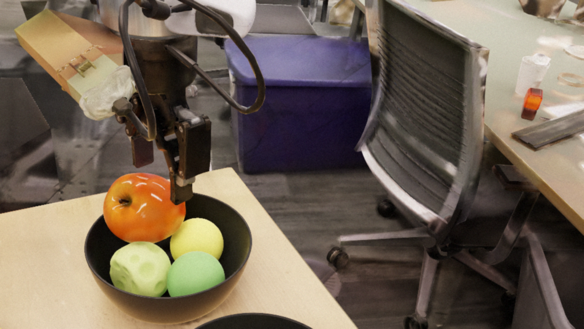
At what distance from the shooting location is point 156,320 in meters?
0.537

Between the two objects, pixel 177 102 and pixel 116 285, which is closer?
pixel 177 102

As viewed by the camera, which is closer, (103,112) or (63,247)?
(103,112)

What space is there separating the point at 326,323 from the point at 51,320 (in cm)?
28.2

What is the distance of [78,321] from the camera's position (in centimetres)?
55.7

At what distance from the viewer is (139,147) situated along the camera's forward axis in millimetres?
577

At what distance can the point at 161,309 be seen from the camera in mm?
518

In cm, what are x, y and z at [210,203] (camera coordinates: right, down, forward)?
(-9.6, 4.6, 64.6)

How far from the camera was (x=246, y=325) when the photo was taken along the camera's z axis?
1.659ft

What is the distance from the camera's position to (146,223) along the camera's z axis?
55.7 cm

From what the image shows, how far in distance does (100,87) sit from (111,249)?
274 mm

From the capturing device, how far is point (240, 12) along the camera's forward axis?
44.1cm

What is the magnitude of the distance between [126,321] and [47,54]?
0.923 ft

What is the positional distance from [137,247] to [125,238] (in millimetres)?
20

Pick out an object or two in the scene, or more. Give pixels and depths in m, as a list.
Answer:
- orange-red toy fruit (138, 196): 0.559 m

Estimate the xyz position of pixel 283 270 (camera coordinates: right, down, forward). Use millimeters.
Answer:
(-10, 125, 648)

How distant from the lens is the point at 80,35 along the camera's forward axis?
1.418 feet
